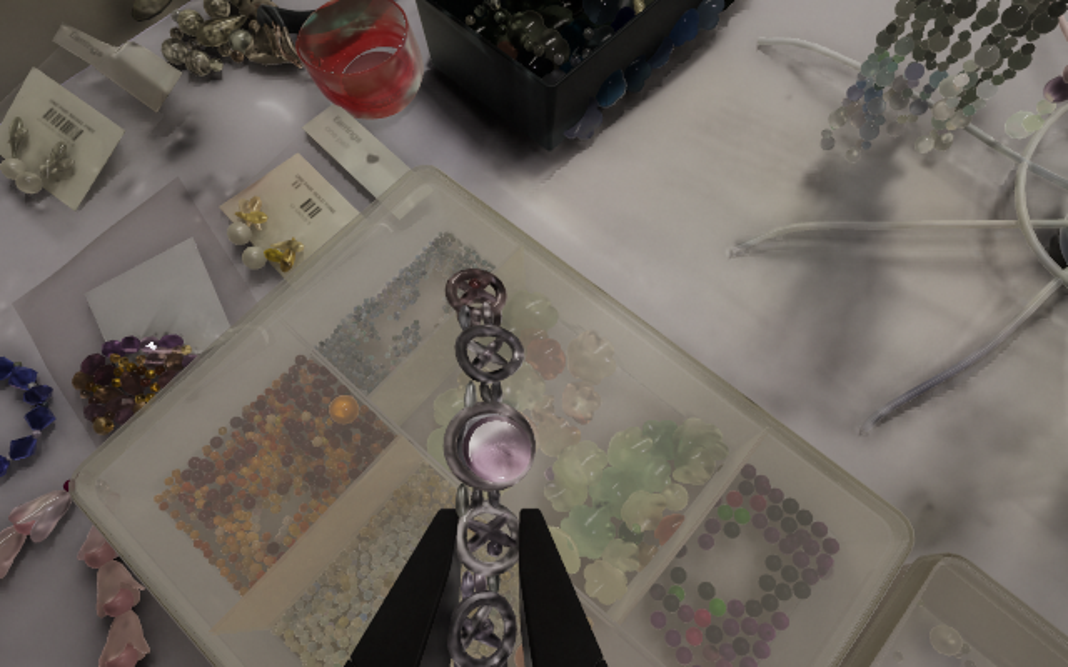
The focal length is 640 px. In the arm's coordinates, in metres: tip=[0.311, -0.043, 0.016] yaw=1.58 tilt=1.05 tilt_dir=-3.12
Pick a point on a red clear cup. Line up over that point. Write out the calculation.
Red clear cup: pixel (359, 24)
Where the gripper would land: (497, 536)
Offset right in the picture: about -0.061 m
Offset up in the picture: about 0.202 m
Picture right, in the arm's axes = (cos(yaw), sin(yaw)) = (cos(1.58), sin(1.58)) = (-0.009, 1.000)
Picture up, in the arm's axes = (-sin(yaw), cos(yaw)) = (-1.000, -0.009)
Move = offset right * picture right + offset up * picture up = -0.061 * (-0.009, 1.000) + 0.202 * (-1.000, -0.009) = (-0.201, -0.063) m
Goal = tip + move = (0.311, -0.043) + (-0.201, -0.063) = (0.110, -0.106) m
Length of the move = sqrt((-0.201)^2 + (-0.063)^2) = 0.211 m
Lined up before moving (within 0.02 m)? 0.211 >= 0.02, so no
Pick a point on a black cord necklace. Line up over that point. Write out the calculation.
Black cord necklace: pixel (272, 42)
Where the gripper would land: (497, 536)
Offset right in the picture: about -0.097 m
Offset up in the picture: about 0.197 m
Picture right, in the arm's axes = (cos(yaw), sin(yaw)) = (cos(1.58), sin(1.58)) = (-0.009, 1.000)
Picture up, in the arm's axes = (-sin(yaw), cos(yaw)) = (-1.000, -0.009)
Move = offset right * picture right + offset up * picture up = -0.097 * (-0.009, 1.000) + 0.197 * (-1.000, -0.009) = (-0.196, -0.099) m
Goal = tip + move = (0.311, -0.043) + (-0.196, -0.099) = (0.115, -0.142) m
Length of the move = sqrt((-0.196)^2 + (-0.099)^2) = 0.220 m
Lined up before moving (within 0.02 m)? 0.220 >= 0.02, so no
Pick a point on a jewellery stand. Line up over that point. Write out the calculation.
Jewellery stand: pixel (1047, 14)
Where the gripper would land: (497, 536)
Offset right in the picture: about 0.132 m
Offset up in the picture: about 0.114 m
Picture right, in the arm's axes = (cos(yaw), sin(yaw)) = (cos(1.58), sin(1.58)) = (-0.009, 1.000)
Picture up, in the arm's axes = (-sin(yaw), cos(yaw)) = (-1.000, -0.009)
Move = offset right * picture right + offset up * picture up = 0.132 * (-0.009, 1.000) + 0.114 * (-1.000, -0.009) = (-0.115, 0.131) m
Goal = tip + move = (0.311, -0.043) + (-0.115, 0.131) = (0.196, 0.088) m
Length of the move = sqrt((-0.115)^2 + 0.131^2) = 0.174 m
Lined up before moving (within 0.02 m)? 0.174 >= 0.02, so no
